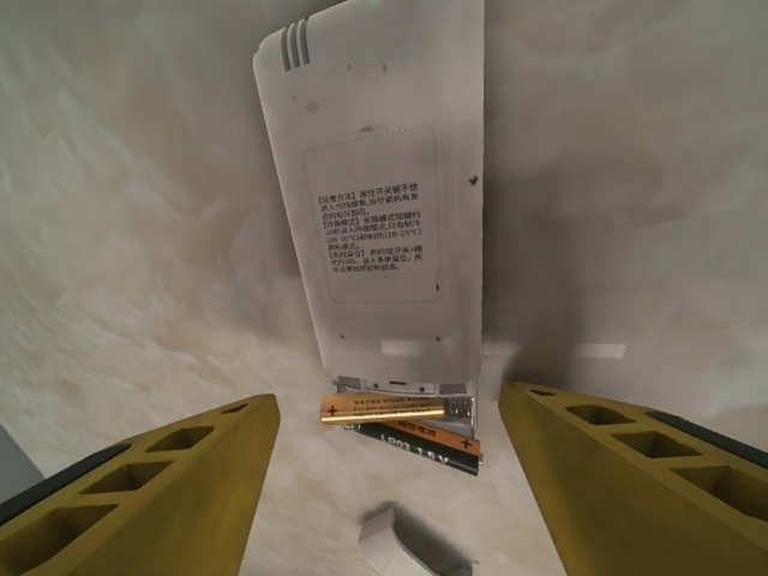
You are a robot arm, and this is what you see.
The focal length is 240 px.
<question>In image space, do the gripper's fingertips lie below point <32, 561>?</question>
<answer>Nope.</answer>
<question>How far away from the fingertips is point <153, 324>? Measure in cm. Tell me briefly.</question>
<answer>The distance separating point <153, 324> from the fingertips is 12.9 centimeters.</answer>
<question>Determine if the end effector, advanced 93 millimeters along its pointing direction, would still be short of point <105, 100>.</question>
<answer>Nope</answer>
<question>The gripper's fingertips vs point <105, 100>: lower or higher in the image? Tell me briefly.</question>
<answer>In the image, the gripper's fingertips appear lower than point <105, 100>.</answer>
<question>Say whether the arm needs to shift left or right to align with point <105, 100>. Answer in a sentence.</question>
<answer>From the hand's current position, point <105, 100> is to the left.</answer>
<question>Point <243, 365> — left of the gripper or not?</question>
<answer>Yep</answer>
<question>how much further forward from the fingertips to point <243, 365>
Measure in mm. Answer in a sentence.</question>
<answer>The forward offset of point <243, 365> from the gripper's fingertips along the gripper's pointing direction is 32 millimeters.</answer>
